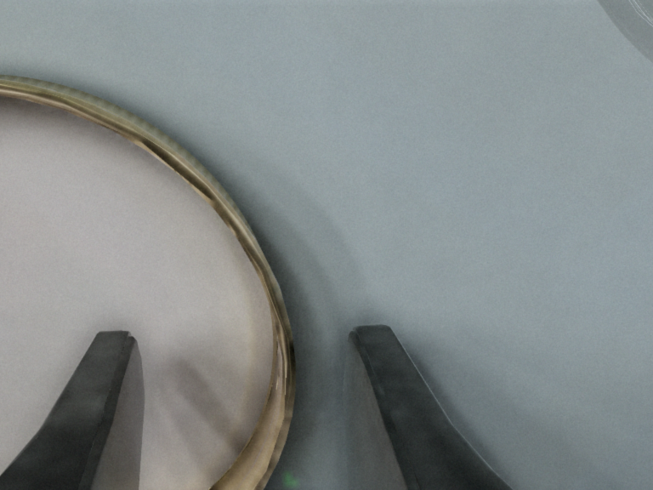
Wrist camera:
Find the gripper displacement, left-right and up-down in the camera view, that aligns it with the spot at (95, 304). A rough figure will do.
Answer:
Left by 0.02 m; up by 0.01 m
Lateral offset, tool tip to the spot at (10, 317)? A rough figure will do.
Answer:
Left by 0.03 m
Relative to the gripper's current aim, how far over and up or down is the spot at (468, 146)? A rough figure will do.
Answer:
Right by 0.03 m; up by 0.04 m
